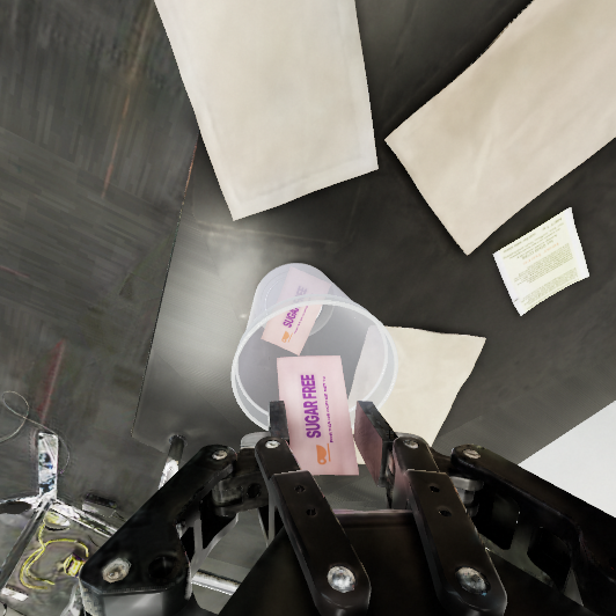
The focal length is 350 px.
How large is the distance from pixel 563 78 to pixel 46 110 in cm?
129.0

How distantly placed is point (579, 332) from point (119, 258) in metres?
1.277

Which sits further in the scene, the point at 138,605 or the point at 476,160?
the point at 476,160

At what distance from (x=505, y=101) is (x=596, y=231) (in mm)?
129

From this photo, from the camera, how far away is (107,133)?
106.5cm

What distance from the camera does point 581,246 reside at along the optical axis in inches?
12.32

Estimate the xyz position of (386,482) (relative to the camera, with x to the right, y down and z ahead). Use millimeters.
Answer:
(28, 67, 130)

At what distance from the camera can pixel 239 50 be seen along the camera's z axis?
22.4cm

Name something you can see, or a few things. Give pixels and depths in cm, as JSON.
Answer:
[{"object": "beige paper", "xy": [576, 56], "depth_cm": 25.8}]

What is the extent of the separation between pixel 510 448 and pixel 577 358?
11.7 centimetres

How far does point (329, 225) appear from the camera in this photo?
27.4 cm

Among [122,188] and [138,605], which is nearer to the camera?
[138,605]

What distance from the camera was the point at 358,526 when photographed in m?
0.086

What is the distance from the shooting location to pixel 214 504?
0.106 m

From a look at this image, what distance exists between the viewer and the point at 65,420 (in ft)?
4.655

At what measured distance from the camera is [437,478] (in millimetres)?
98

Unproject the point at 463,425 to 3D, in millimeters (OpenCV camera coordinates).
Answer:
(156, 127, 375)

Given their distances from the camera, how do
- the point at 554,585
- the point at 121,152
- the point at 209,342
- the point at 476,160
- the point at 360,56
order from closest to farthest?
the point at 554,585 < the point at 360,56 < the point at 476,160 < the point at 209,342 < the point at 121,152
